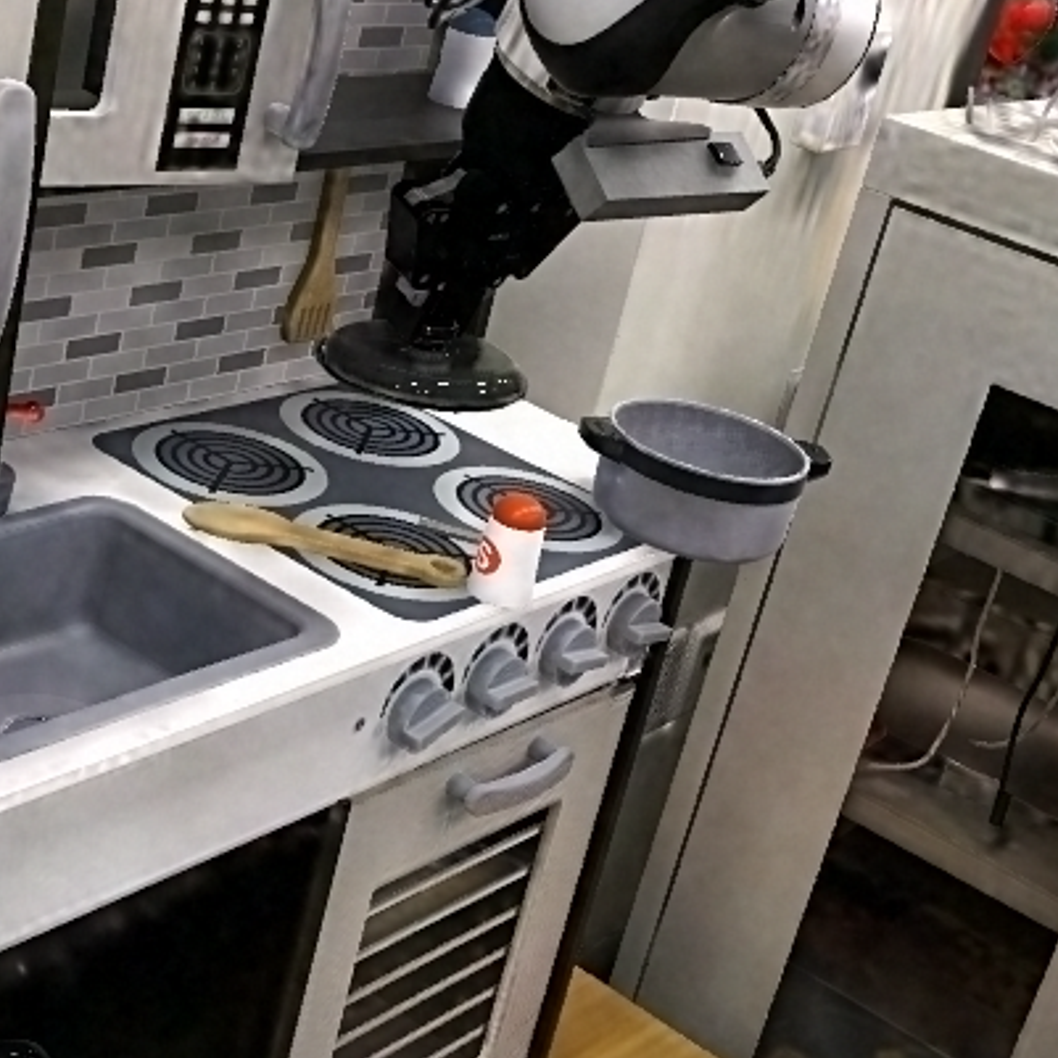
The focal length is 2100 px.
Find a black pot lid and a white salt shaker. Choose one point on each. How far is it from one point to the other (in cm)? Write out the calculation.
Black pot lid: at (370, 370), depth ≈ 115.9 cm
White salt shaker: at (489, 576), depth ≈ 113.0 cm
Offset across the image ≈ 12.9 cm
Depth offset = 115.9 − 113.0 = 2.9 cm
Straight-line distance = √(offset across the image² + depth offset²) = √(12.9² + 2.9²) = 13.2 cm
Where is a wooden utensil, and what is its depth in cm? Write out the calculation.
Location: (246, 521)
Opposite edges: (185, 510), (466, 574)
Size in the image = √((466 − 185)² + (574 − 510)²) = 288 px
True size ≈ 15.8 cm
Distance from the camera = focal length × true size ÷ size in the image = 2100 × 15.8 ÷ 288 = 115.2 cm
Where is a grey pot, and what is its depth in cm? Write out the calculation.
Location: (674, 484)
Opposite edges: (586, 444), (794, 513)
Size in the image = √((794 − 586)² + (513 − 444)²) = 219 px
True size ≈ 13.0 cm
Distance from the camera = focal length × true size ÷ size in the image = 2100 × 13.0 ÷ 219 = 124.7 cm
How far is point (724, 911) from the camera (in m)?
1.780
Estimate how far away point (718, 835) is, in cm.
177.0
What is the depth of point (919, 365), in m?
1.585
